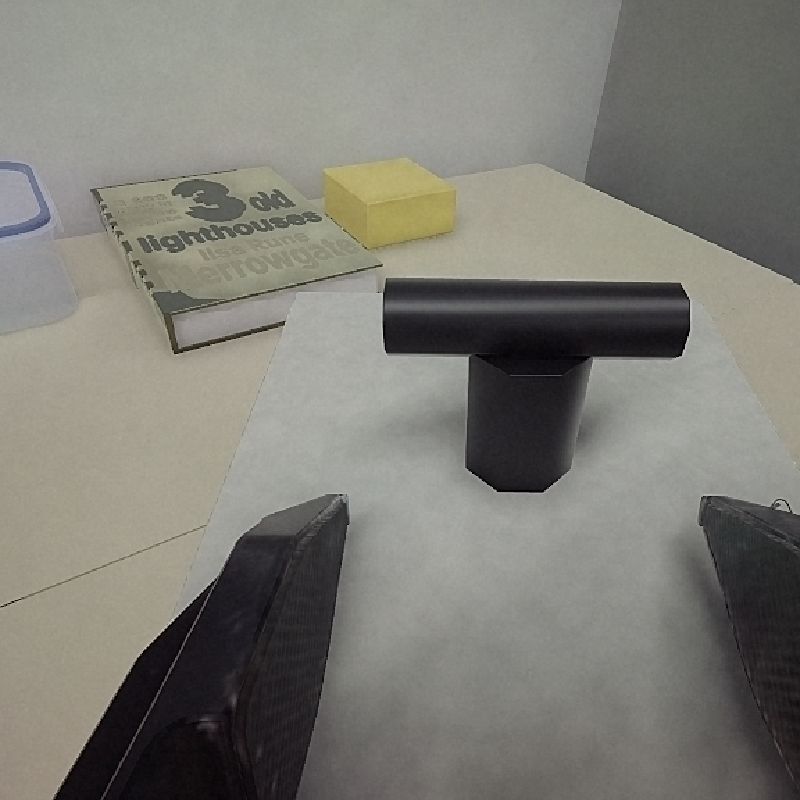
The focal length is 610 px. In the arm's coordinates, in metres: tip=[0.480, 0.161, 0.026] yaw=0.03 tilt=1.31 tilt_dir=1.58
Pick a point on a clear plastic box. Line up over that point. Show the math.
Clear plastic box: at (9, 282)
Spot straight below the gripper: (517, 544)
Gap right in the image ~ -0.309 m
Gap up in the image ~ 0.295 m
Image right, in the arm's axes = (cos(yaw), sin(yaw)) = (cos(0.03), sin(0.03)) = (1.000, 0.030)
Image up, in the arm's axes = (-sin(yaw), cos(yaw)) = (-0.030, 1.000)
Move = gap right * image right + gap up * image up = -0.309 * (1.000, 0.030) + 0.295 * (-0.030, 1.000) = (-0.318, 0.286) m
New position = tip + move = (0.480, 0.161) + (-0.318, 0.286) = (0.162, 0.447) m
Distance to move = sqrt((-0.318)**2 + 0.286**2) = 0.428 m
Already lined up (within 0.02 m)? 0.428 >= 0.02, so no
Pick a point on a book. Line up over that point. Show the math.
Book: at (232, 257)
Spot straight below the gripper: (517, 544)
Gap right in the image ~ -0.181 m
Gap up in the image ~ 0.363 m
Image right, in the arm's axes = (cos(yaw), sin(yaw)) = (cos(0.03), sin(0.03)) = (1.000, 0.030)
Image up, in the arm's axes = (-sin(yaw), cos(yaw)) = (-0.030, 1.000)
Move = gap right * image right + gap up * image up = -0.181 * (1.000, 0.030) + 0.363 * (-0.030, 1.000) = (-0.192, 0.358) m
New position = tip + move = (0.480, 0.161) + (-0.192, 0.358) = (0.288, 0.519) m
Distance to move = sqrt((-0.192)**2 + 0.358**2) = 0.406 m
Already lined up (within 0.02 m)? 0.406 >= 0.02, so no
